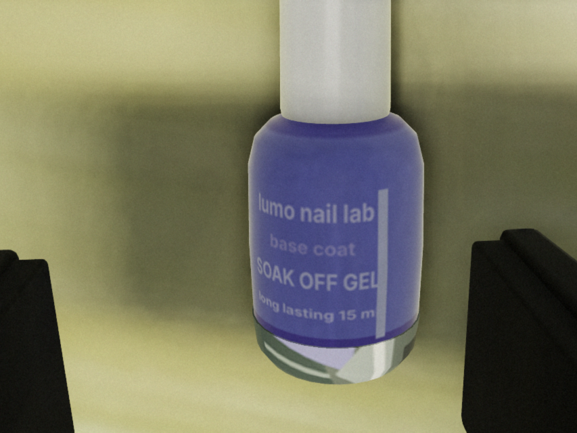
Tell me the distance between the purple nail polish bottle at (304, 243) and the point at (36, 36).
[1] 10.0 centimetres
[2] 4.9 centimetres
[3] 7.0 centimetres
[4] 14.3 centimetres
[3] 7.0 centimetres
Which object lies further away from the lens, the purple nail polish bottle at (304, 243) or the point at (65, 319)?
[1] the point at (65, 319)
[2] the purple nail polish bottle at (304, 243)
[1] the point at (65, 319)
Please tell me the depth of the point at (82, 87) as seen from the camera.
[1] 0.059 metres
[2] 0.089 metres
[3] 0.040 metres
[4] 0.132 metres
[4] 0.132 metres
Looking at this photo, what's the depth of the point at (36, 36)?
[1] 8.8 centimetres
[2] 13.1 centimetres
[2] 13.1 centimetres
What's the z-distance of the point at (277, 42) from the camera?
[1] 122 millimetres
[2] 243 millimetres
[1] 122 millimetres
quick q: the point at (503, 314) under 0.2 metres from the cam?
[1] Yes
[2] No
[1] Yes
